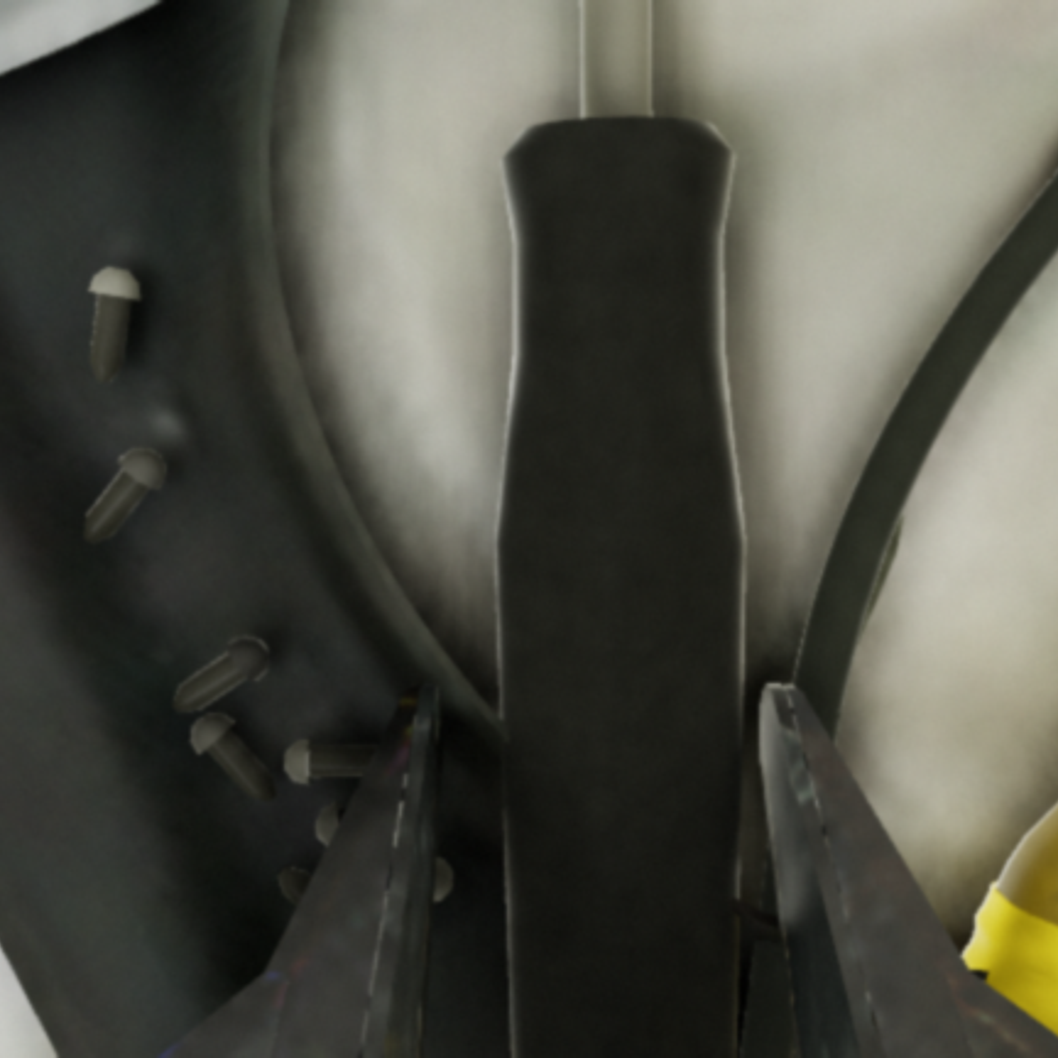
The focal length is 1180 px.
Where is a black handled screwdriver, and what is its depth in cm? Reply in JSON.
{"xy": [608, 713], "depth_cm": 8.4}
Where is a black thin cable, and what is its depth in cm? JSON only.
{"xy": [853, 566], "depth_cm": 9.7}
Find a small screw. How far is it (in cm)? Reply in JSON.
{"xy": [317, 757], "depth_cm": 10.0}
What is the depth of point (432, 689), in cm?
9.1
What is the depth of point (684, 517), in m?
0.083
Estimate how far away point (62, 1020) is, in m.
0.100
